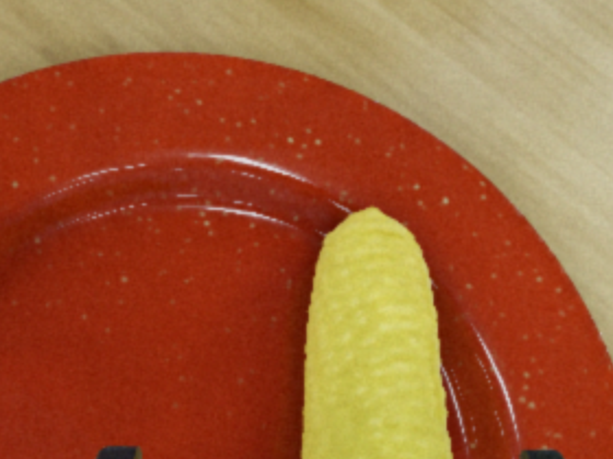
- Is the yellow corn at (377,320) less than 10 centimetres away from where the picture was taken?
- Nope.
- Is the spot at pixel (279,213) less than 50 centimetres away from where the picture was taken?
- Yep.
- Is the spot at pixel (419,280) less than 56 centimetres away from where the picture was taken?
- Yep.
